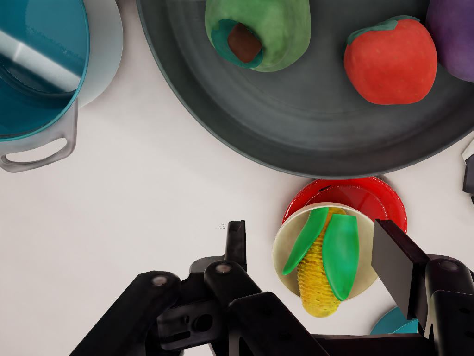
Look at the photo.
**Question:** How far does the arm still need to advance before the fingertips are even with the red toy at x=393, y=45? (in centimetres)
**Answer:** 7.7 centimetres

**Question:** Side of the surface at x=433, y=69 with respect to the end effector: left or right?
**Answer:** right

**Question:** Left or right: where is the red toy at x=393, y=45 relative to the jaws?
**Answer:** right

